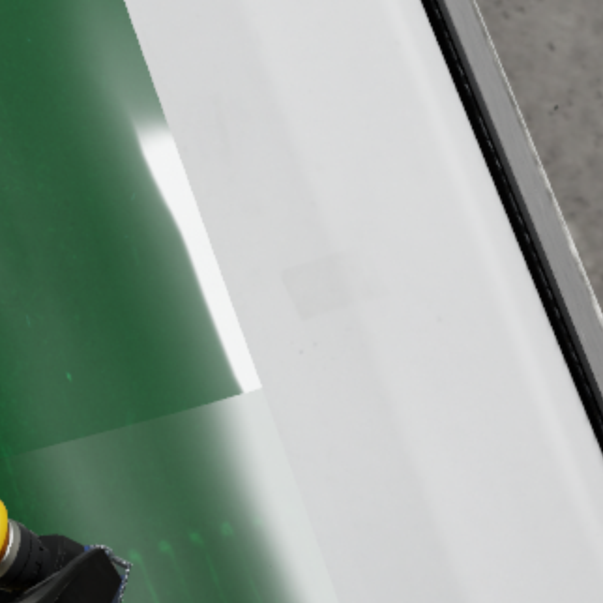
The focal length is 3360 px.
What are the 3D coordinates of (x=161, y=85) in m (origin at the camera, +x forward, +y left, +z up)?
(1.671, 0.069, 0.108)

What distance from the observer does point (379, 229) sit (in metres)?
1.649

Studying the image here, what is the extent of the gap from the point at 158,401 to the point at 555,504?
205mm

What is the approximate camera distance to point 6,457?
4.923 feet

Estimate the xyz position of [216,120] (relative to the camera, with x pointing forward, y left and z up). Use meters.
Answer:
(1.665, 0.042, 0.090)

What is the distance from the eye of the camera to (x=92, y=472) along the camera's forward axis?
150.3 centimetres

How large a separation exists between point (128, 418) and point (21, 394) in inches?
1.94

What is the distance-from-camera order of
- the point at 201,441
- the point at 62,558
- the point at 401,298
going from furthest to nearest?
the point at 401,298, the point at 201,441, the point at 62,558

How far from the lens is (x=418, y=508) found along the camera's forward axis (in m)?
1.587

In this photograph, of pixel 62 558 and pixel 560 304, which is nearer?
pixel 62 558

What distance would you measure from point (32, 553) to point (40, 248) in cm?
22.5

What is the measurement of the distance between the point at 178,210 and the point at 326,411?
12.4 cm

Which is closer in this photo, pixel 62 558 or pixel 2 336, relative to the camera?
pixel 62 558

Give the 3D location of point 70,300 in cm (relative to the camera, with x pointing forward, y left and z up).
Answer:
(153.9, 10.6, 0.0)

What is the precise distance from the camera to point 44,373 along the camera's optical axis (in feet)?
4.992

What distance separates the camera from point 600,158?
61.84 inches

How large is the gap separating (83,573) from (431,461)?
0.274 m

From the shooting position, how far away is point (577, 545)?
1.587 m

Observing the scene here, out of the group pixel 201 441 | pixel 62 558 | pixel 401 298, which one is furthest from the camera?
pixel 401 298

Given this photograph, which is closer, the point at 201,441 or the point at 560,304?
the point at 201,441

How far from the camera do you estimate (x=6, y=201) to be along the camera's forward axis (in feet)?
5.111

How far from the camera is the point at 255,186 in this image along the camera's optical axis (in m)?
1.652

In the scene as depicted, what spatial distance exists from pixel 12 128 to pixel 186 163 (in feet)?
0.367
